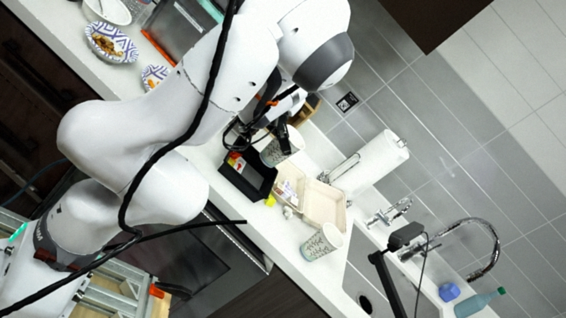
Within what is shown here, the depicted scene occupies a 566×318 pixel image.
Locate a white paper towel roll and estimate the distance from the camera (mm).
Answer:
(377, 149), 1591 mm

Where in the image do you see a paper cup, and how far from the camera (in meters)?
(312,249), 1.346 meters

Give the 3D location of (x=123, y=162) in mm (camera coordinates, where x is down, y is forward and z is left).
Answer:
(4, 668, 233)

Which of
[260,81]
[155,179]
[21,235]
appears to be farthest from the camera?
[21,235]

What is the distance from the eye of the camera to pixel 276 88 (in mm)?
879

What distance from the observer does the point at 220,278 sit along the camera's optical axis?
4.437 feet

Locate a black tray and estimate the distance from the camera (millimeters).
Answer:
(261,185), 1446 millimeters

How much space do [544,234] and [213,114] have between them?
1616 mm

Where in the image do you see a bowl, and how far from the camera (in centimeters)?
(131,51), 133.4 centimeters

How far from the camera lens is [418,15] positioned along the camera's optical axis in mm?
1234

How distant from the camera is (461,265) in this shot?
1.899 meters

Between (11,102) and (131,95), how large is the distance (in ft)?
1.219

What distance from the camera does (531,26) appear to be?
146.6 cm

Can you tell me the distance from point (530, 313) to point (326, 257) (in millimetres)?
1061

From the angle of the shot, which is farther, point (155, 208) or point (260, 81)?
point (155, 208)

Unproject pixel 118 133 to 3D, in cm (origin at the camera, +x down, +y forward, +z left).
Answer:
(-3.6, 64.9, 23.4)

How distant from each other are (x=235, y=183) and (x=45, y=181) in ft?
1.995

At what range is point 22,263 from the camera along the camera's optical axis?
76.6cm

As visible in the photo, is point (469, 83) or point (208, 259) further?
point (469, 83)

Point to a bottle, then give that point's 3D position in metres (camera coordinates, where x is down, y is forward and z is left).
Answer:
(480,300), at (0.575, 1.856, -0.801)

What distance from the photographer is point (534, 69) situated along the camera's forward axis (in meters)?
1.518

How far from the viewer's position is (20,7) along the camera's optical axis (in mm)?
1171
